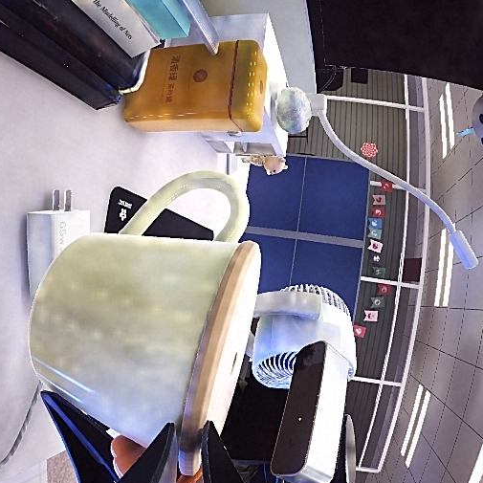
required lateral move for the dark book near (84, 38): left
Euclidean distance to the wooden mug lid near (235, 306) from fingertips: 4 centimetres
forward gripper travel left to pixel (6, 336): 11 centimetres
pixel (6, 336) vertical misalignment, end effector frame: down 3 centimetres
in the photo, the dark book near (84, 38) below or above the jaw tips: above
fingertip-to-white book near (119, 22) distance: 25 centimetres
